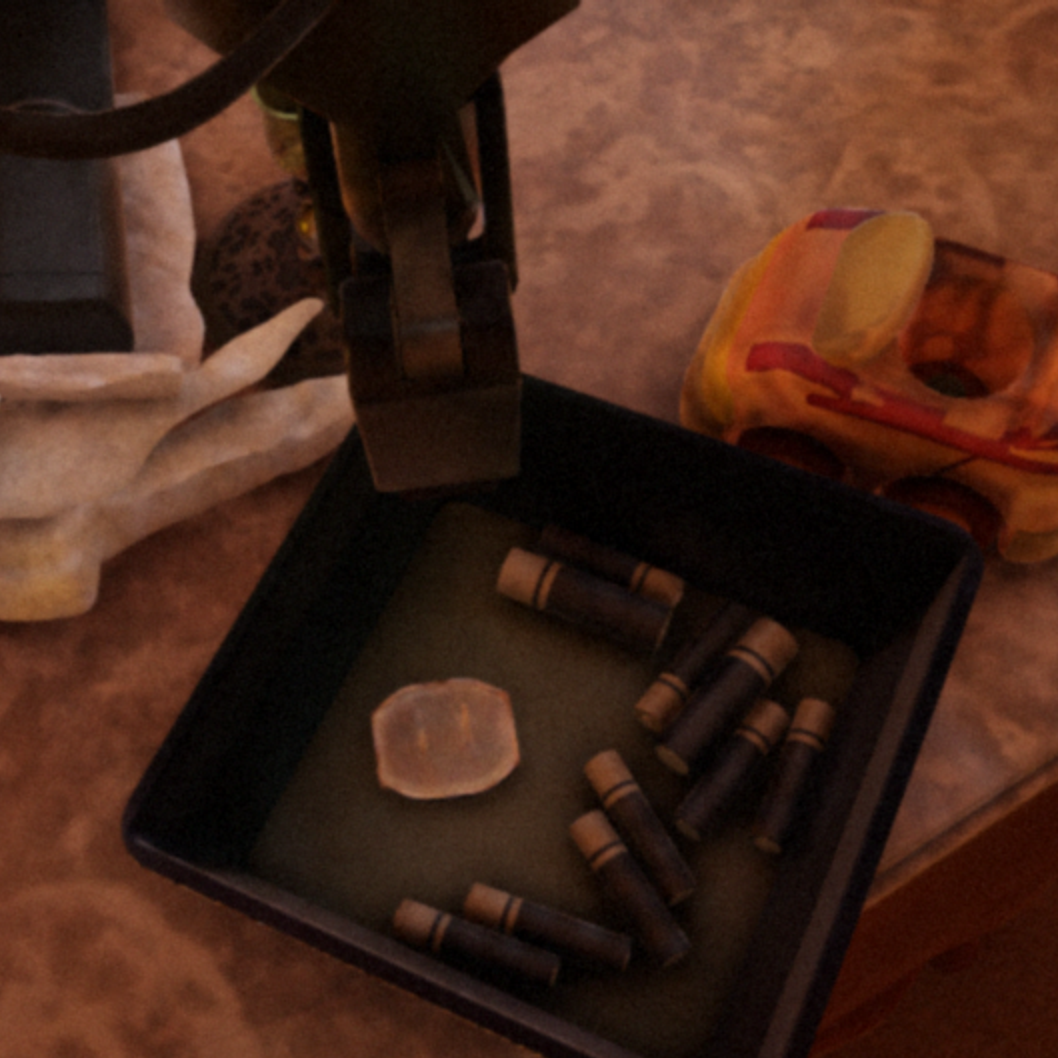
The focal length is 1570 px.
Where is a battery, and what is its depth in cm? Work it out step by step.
Location: (647, 629)
Edge pixels: (502, 568), (665, 630)
Size in the image = sqrt((665 - 502)^2 + (630 - 568)^2) = 174 px
Actual size: about 5.0 cm
Distance = focal length * actual size / size in the image = 1570 * 5.0 / 174 = 45.1 cm
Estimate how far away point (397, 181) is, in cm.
24.5
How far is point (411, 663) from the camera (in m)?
0.46
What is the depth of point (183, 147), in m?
0.57
